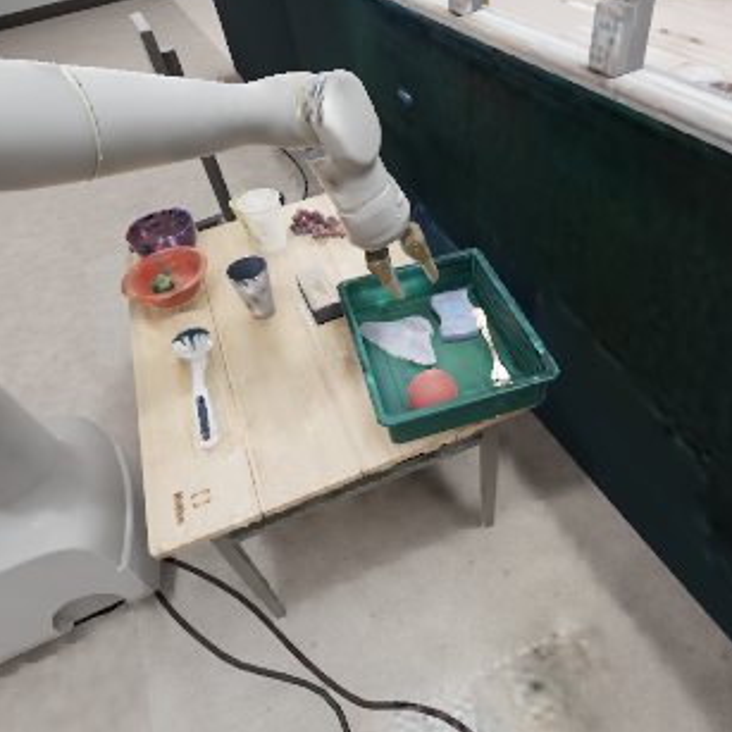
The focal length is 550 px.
Q: Report the depth value at the orange bowl near column 191, row 263.
A: I'd estimate 115.5 cm.
Q: How far into the scene is the grey cloth near column 413, row 335, counting from the camera?
A: Somewhere near 92.1 cm.
Q: Distance of the purple bowl near column 156, row 239 from the lens?
A: Looks like 127.4 cm.
